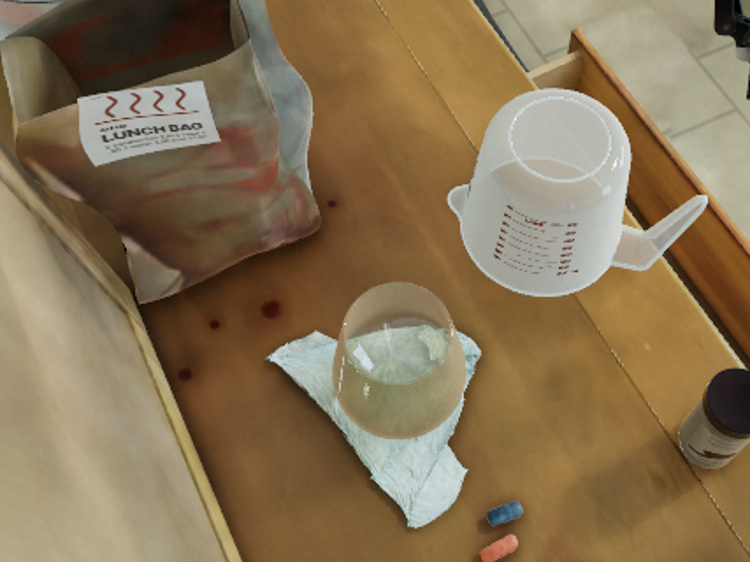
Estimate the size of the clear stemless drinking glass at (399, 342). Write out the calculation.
Actual size ≈ 10.4 cm
Opposite edges: (399, 282), (399, 439)
Size in pixels = 439 - 282 = 157 px
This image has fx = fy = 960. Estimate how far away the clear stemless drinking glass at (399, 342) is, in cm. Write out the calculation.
Depth = focal length · actual size / size in pixels = 960 · 10.4 / 157 = 63.6 cm
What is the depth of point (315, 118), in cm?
82.8
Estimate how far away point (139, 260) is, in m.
0.672
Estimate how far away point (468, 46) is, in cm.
87.7
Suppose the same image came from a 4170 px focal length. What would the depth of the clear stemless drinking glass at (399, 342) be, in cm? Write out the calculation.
Depth = focal length · actual size / size in pixels = 4170 · 10.4 / 157 = 276.2 cm
